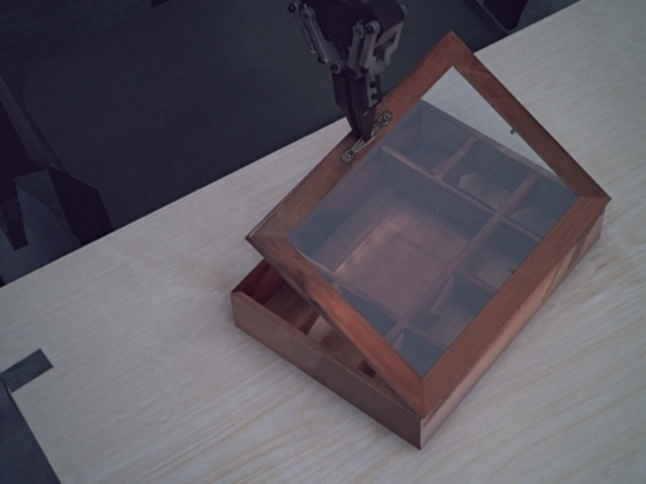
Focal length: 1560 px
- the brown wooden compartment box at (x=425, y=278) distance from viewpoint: 4.0 ft
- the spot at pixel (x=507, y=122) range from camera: 4.2 ft
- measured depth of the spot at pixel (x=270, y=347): 4.2 ft
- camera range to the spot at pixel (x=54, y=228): 6.3 ft
